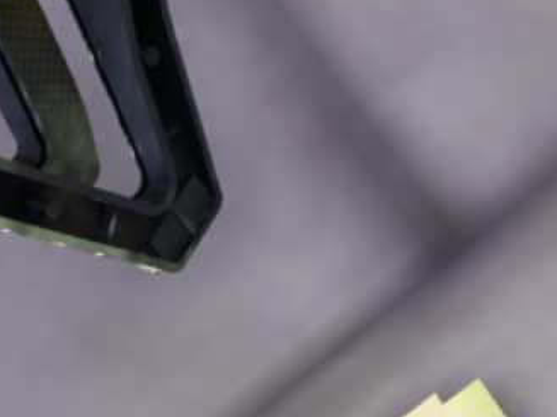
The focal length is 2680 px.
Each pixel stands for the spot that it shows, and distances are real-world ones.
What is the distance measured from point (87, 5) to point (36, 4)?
2.9cm

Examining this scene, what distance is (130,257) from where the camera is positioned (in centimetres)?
37.9

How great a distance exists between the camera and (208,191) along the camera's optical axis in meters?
0.39

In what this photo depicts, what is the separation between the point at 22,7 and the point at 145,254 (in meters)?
0.04

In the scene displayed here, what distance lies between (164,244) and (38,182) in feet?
0.08

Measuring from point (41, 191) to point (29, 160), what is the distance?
0.04 meters

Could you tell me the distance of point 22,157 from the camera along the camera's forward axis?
405 millimetres

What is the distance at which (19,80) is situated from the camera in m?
0.40

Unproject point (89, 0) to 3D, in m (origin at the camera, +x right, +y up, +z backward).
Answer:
(-0.026, 0.028, -0.366)

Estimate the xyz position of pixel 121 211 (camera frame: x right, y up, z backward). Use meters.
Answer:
(-0.022, 0.000, -0.381)

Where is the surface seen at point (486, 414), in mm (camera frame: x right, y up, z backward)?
(31, -31, -405)

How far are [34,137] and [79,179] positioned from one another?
0.036ft

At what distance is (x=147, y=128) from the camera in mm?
377

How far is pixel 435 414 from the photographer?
405mm

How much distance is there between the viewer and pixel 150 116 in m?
0.38

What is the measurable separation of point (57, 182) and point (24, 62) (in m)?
0.04

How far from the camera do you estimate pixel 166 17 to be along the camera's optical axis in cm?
37.1

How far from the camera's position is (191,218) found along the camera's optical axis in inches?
15.33
